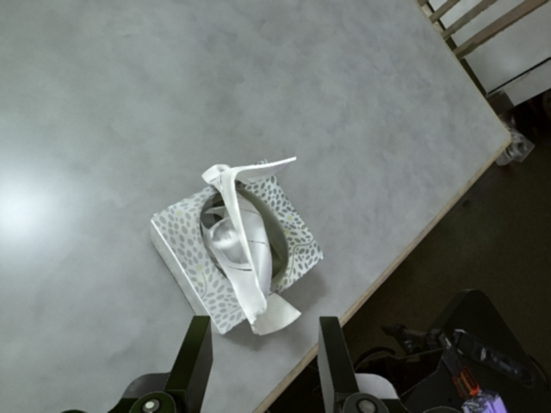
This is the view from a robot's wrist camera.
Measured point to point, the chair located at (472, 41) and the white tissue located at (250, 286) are 39 inches apart.
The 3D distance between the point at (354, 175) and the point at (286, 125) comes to 5 inches.
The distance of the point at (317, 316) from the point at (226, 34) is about 16 inches.
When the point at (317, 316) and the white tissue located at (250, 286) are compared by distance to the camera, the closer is the white tissue located at (250, 286).
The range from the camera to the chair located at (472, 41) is 34 inches.
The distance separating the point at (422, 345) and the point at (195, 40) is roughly 22 inches.
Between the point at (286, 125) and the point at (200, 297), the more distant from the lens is the point at (286, 125).
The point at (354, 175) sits 19 inches from the camera.
